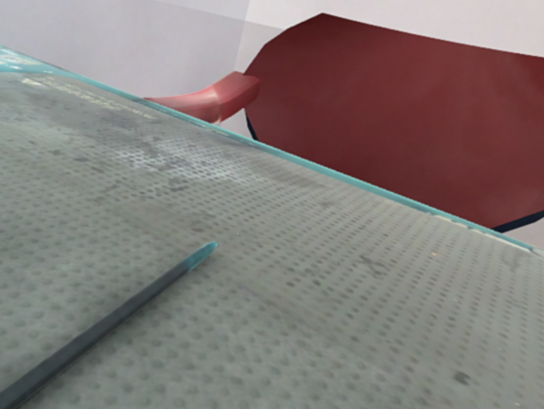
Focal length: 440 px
<question>Which is farther away in this picture, pixel (76, 197) or pixel (283, 63)?
Options: pixel (283, 63) | pixel (76, 197)</question>
<answer>pixel (283, 63)</answer>
<question>Pixel (72, 90) closer than pixel (285, 182)?
Options: Yes | No</question>
<answer>No</answer>
<question>Who's farther from the camera here, pixel (183, 157) or pixel (478, 385)?
Options: pixel (183, 157) | pixel (478, 385)</question>
<answer>pixel (183, 157)</answer>
<question>Estimate the distance between the camera and pixel (325, 264).
Options: 15 centimeters | 9 centimeters</question>
<answer>15 centimeters</answer>
<question>How far do you reckon pixel (183, 157) is from pixel (325, 264)?
Options: 3 centimeters | 10 centimeters | 5 centimeters</question>
<answer>10 centimeters</answer>
